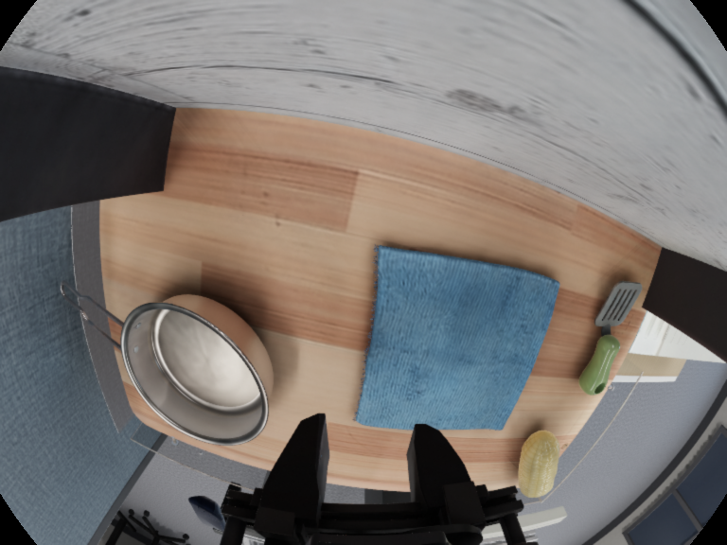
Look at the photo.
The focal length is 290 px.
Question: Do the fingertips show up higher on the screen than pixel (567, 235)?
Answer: No.

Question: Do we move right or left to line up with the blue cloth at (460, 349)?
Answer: Looks like right.

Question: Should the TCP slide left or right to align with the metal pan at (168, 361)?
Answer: I'm going with left.

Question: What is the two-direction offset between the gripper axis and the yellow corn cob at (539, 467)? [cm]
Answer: It's 12.5 cm to the right and 8.1 cm down.

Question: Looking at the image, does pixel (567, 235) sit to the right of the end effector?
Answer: yes

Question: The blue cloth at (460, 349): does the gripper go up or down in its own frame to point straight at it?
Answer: Move up.

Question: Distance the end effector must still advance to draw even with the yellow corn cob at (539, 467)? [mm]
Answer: It's 19 mm.

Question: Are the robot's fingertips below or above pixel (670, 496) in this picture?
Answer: In the picture, the robot's fingertips are above pixel (670, 496).

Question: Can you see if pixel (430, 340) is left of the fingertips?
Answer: no

